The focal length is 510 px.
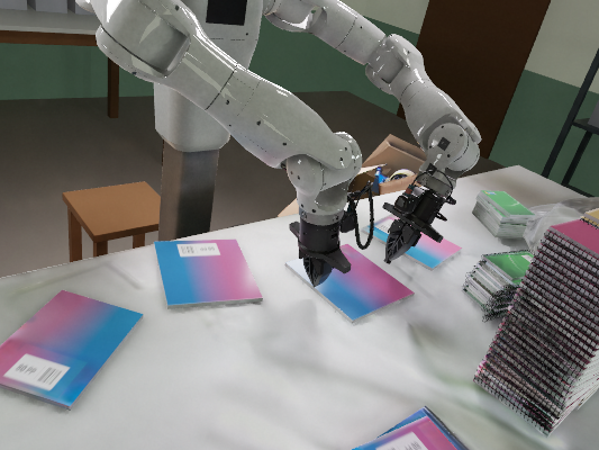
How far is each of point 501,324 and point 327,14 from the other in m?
0.750

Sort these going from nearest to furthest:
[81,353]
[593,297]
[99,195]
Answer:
[593,297] < [81,353] < [99,195]

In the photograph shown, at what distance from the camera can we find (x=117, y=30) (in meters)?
0.657

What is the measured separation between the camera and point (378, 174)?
1658 mm

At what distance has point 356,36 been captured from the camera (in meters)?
1.160

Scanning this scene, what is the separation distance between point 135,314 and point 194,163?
45.6 cm

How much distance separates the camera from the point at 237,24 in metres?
1.025

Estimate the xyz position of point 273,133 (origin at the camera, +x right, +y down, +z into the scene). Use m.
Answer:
(-0.036, -0.127, 0.708)

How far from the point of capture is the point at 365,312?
93.0 centimetres

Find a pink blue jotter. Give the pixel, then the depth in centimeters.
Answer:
(28,368), 68.5 centimeters

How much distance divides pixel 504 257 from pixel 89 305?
77.8 centimetres

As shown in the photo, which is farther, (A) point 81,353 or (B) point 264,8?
(B) point 264,8

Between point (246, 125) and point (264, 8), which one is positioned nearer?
point (246, 125)

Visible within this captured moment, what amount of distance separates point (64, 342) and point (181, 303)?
189 mm

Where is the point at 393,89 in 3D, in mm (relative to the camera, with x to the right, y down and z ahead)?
(218, -312, 1179)

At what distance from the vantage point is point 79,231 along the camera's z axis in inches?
71.57

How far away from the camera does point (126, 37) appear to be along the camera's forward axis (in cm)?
65.7

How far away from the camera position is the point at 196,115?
108.4cm
